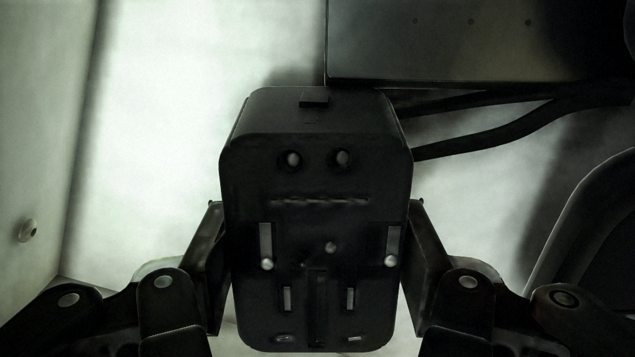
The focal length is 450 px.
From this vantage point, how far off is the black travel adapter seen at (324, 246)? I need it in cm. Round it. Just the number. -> 12
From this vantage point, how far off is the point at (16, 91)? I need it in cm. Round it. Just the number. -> 12
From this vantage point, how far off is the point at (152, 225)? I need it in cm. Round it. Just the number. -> 18
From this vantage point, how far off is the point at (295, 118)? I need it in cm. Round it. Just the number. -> 12
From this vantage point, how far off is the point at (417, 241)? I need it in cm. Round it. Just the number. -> 12
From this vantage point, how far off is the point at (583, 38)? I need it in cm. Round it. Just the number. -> 13
